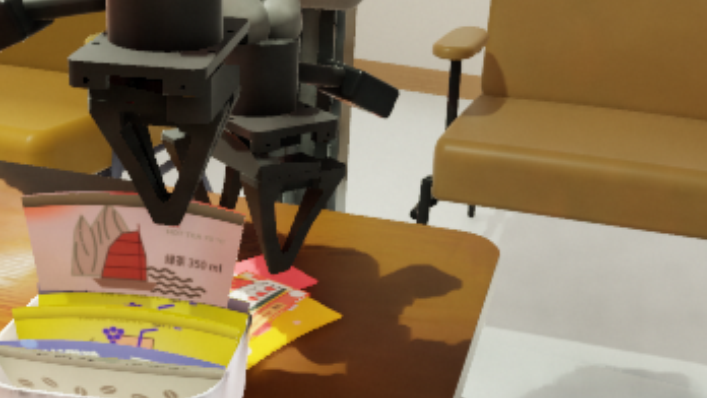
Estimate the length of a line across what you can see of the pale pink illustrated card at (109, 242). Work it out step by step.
Physical size ≈ 11.4 cm
Edge pixels: (28, 235), (237, 254)
Size in pixels = √((237 − 28)² + (254 − 235)²) = 210 px
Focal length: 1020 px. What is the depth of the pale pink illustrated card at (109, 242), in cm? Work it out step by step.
Depth = focal length × physical size ÷ size in pixels = 1020 × 11.4 ÷ 210 = 55.4 cm
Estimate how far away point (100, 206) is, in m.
0.538
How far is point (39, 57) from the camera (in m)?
2.172
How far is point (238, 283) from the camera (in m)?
0.707
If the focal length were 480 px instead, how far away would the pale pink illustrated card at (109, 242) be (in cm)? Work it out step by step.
Depth = focal length × physical size ÷ size in pixels = 480 × 11.4 ÷ 210 = 26.1 cm
